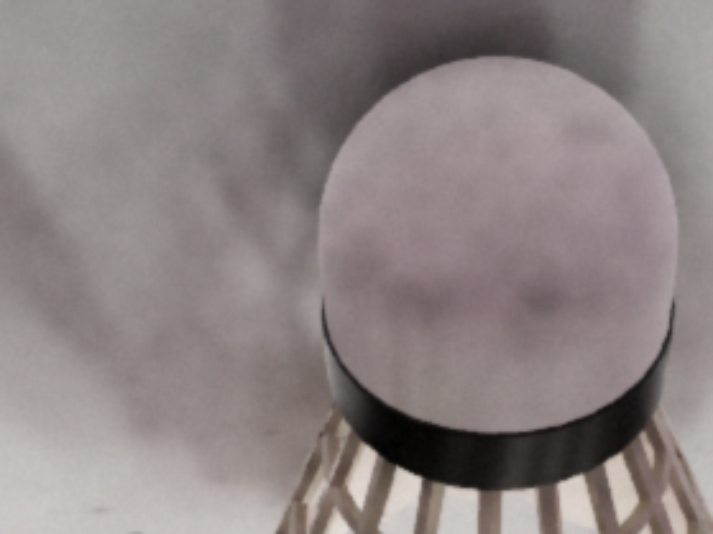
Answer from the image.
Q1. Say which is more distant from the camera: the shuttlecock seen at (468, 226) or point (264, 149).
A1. point (264, 149)

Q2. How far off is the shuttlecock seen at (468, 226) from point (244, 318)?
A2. 4.8 cm

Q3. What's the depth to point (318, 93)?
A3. 11.6 cm

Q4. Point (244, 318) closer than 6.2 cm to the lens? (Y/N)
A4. N

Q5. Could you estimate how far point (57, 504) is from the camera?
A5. 17.3 cm

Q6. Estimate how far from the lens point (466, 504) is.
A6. 18.4 cm

